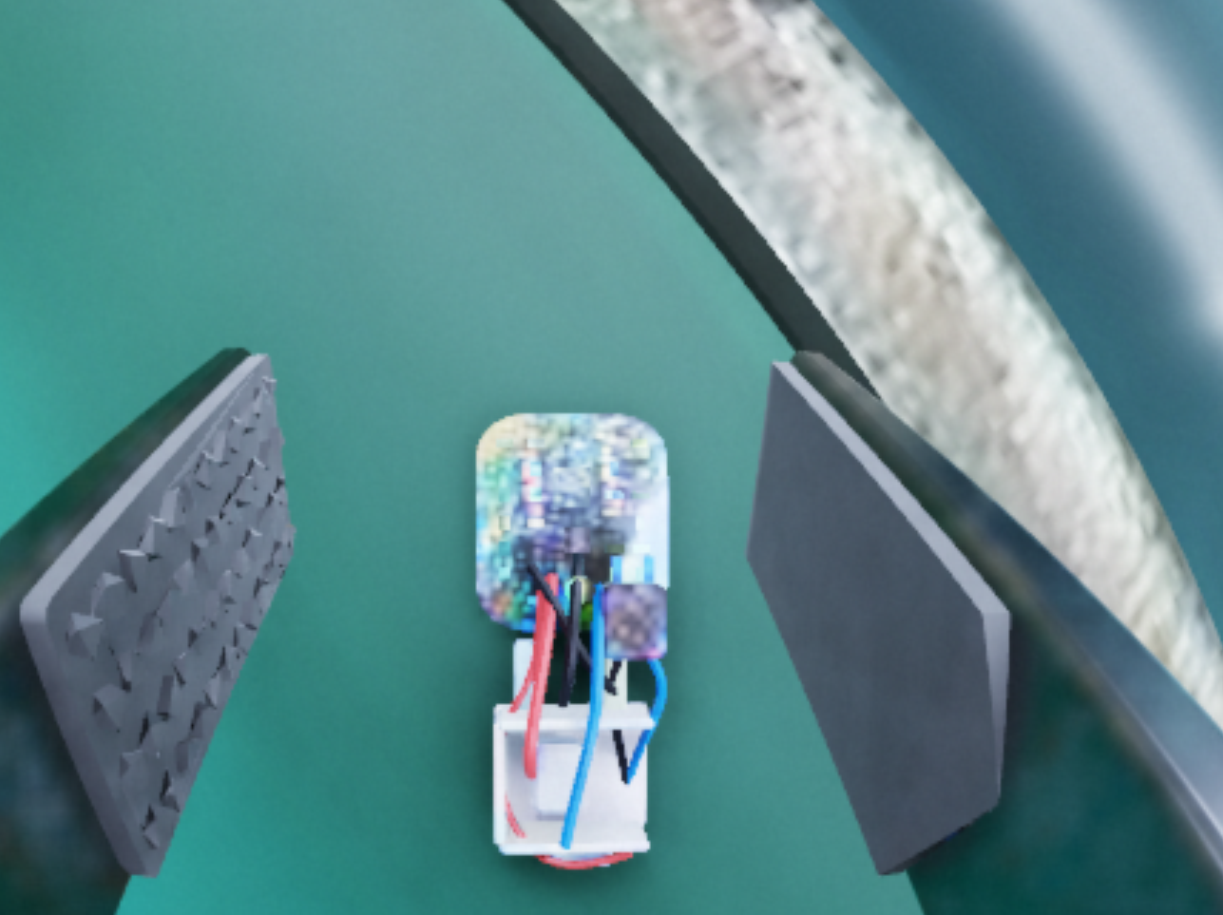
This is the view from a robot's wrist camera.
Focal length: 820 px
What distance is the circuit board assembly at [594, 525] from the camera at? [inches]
about 6.2in
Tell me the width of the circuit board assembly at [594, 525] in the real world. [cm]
about 2.8cm
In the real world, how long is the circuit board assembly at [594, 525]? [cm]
about 9.0cm
